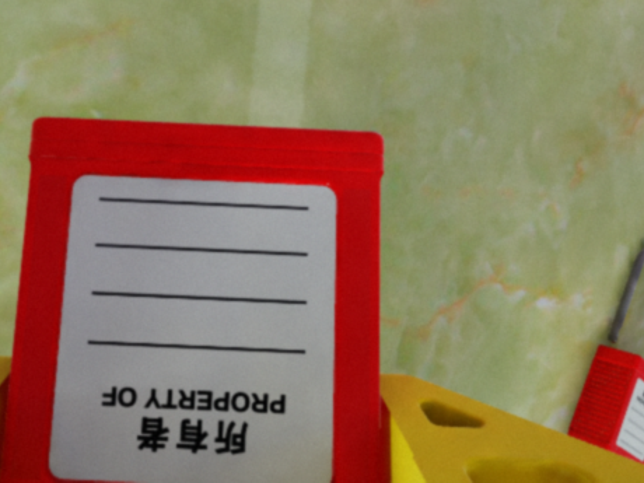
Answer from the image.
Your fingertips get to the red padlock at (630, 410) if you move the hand 17.3 centimeters to the right, 19.7 centimeters down and 19.3 centimeters forward.
